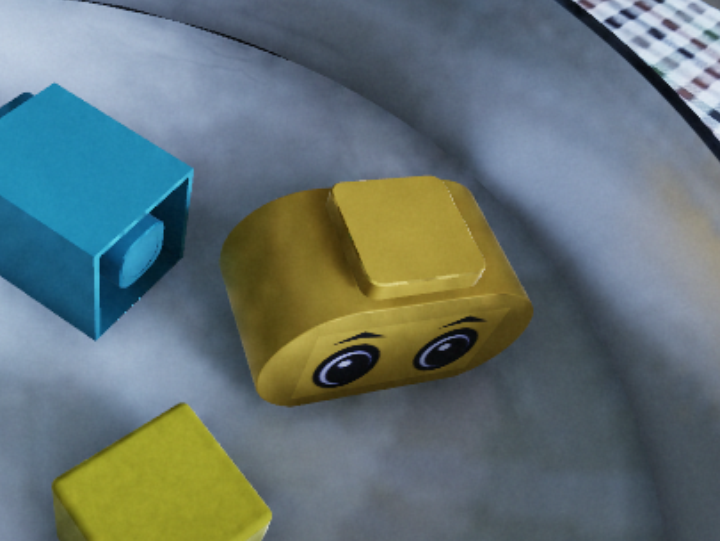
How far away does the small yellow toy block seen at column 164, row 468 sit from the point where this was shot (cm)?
13.9 centimetres
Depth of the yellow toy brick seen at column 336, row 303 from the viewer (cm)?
15.7 centimetres
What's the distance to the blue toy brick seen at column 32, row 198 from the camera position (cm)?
15.9 centimetres
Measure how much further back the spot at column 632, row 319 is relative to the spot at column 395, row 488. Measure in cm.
2.8 centimetres
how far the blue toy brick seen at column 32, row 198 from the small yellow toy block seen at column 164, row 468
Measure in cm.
6.1 centimetres
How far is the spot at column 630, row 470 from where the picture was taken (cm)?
19.5 centimetres
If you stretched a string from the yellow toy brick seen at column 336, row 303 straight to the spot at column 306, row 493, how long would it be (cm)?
4.3 centimetres
